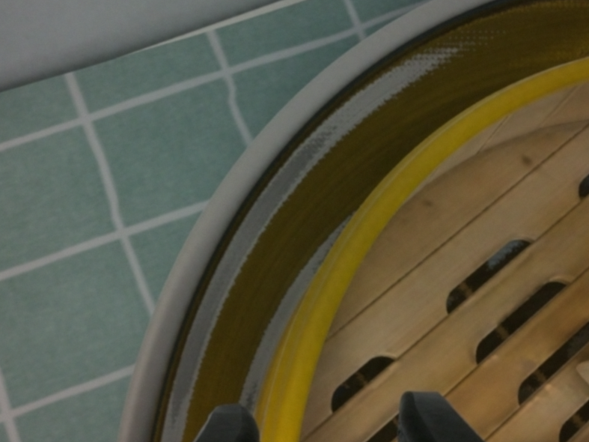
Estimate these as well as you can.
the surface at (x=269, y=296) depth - 8.8 in
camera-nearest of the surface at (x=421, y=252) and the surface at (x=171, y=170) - the surface at (x=421, y=252)
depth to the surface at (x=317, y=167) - 8.4 in
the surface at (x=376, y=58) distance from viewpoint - 7.6 in
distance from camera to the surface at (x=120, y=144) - 10.3 in
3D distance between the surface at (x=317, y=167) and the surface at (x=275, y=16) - 3.3 in
